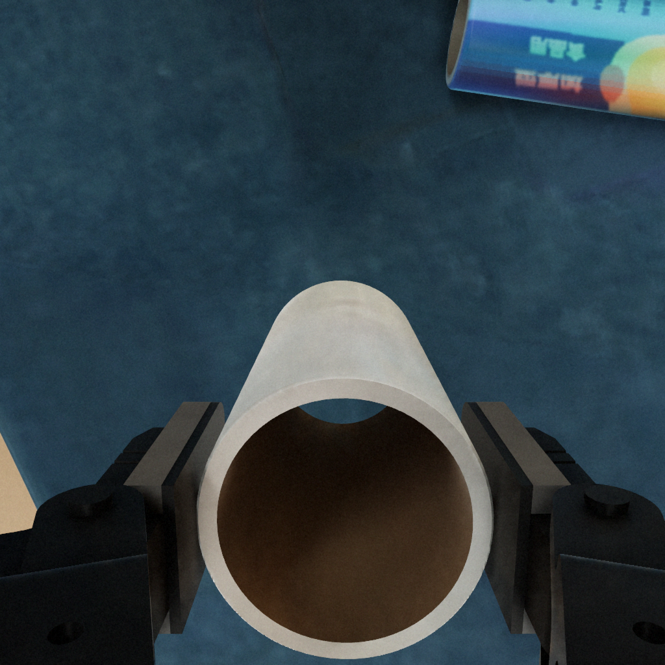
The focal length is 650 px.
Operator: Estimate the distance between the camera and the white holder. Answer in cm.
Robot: 14.2 centimetres
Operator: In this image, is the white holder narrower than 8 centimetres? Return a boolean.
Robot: True
